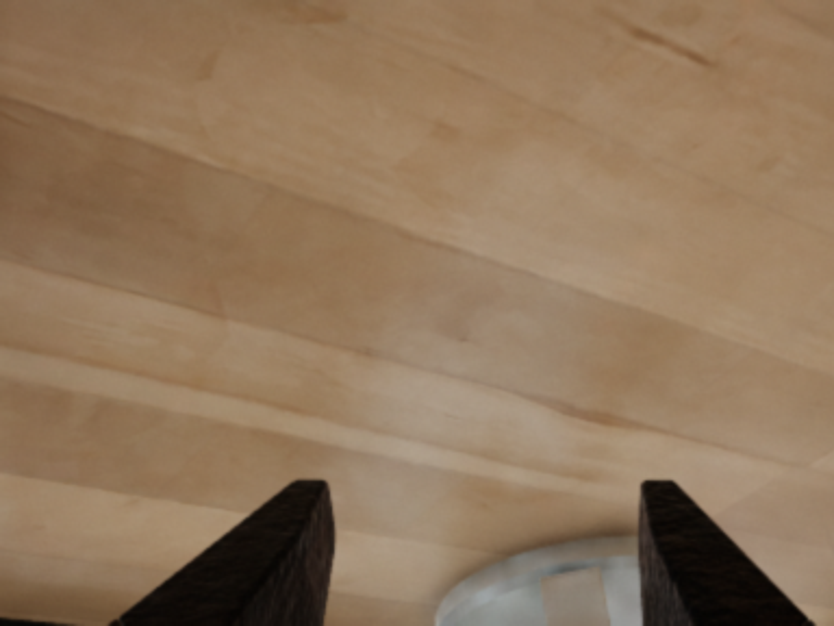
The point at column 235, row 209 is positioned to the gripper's left.
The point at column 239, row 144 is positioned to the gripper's left.
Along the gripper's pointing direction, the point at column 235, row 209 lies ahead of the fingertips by 12.2 centimeters.
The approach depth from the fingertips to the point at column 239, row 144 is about 11.5 centimeters.
